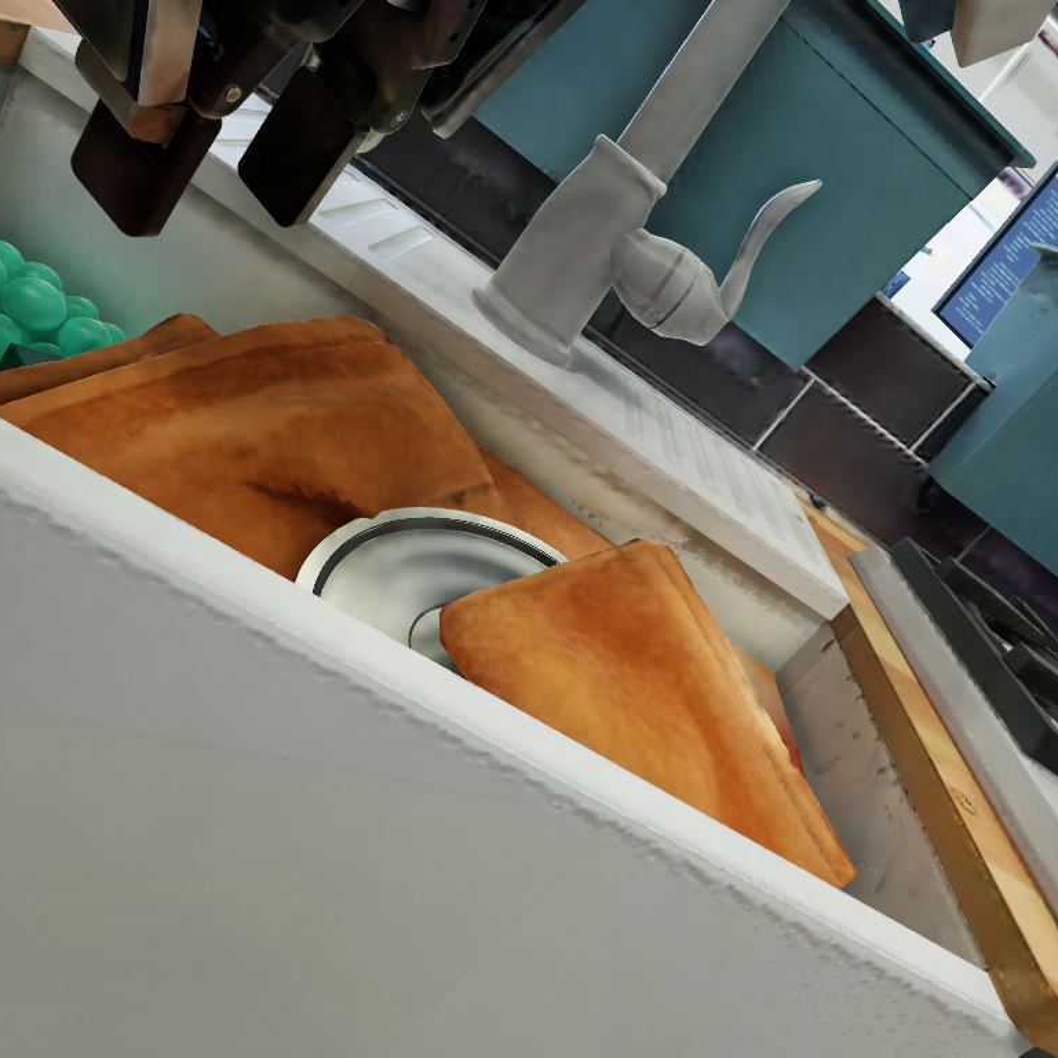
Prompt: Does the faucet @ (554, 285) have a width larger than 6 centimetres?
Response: nope

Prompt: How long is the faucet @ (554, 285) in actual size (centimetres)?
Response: 7.7 centimetres

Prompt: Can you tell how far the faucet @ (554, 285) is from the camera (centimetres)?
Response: 28.9 centimetres

